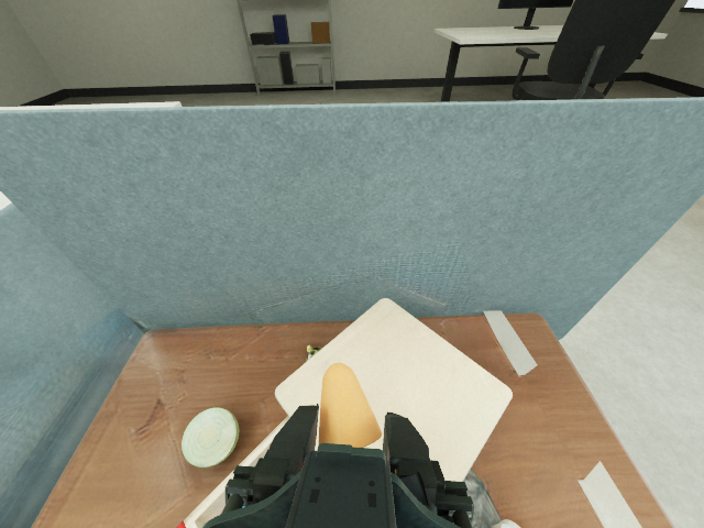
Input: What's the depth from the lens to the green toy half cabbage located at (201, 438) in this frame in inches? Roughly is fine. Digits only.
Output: 11
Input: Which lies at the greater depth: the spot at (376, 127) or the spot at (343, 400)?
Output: spot at (376, 127)
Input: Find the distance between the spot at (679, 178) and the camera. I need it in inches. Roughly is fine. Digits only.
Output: 11
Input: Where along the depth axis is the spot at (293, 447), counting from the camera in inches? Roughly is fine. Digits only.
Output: 5
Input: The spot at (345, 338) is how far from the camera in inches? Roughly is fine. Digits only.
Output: 11
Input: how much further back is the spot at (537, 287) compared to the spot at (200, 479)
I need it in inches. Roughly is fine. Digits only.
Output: 4
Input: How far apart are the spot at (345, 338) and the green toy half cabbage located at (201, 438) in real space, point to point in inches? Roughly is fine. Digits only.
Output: 7
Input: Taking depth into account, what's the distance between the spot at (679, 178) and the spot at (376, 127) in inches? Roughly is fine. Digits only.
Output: 12
